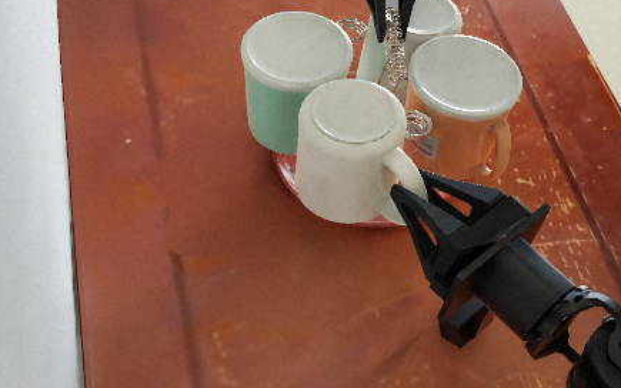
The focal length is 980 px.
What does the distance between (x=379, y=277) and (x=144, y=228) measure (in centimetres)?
21.6

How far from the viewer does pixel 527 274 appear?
28.20 inches

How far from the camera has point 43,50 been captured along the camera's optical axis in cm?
80.6

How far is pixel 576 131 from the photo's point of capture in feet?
3.295

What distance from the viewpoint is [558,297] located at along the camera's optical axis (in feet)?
2.322

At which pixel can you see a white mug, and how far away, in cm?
(329, 183), 79.7 cm

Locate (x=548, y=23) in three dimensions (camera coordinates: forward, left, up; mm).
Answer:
(1106, -269, 193)

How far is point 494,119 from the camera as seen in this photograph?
834 millimetres

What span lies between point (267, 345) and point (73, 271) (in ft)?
0.642

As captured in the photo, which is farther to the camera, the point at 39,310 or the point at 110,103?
the point at 110,103

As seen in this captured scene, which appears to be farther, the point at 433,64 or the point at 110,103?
the point at 110,103

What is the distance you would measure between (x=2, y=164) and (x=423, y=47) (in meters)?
0.481

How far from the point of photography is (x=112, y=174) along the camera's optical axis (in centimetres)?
92.0

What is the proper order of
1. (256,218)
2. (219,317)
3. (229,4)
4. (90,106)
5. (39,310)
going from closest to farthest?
1. (39,310)
2. (219,317)
3. (256,218)
4. (90,106)
5. (229,4)

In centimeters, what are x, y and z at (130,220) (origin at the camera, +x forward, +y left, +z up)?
(88.9, 16.4, -2.4)

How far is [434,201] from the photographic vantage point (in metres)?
0.788

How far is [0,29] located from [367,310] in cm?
43.7

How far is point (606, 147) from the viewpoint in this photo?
99.4cm
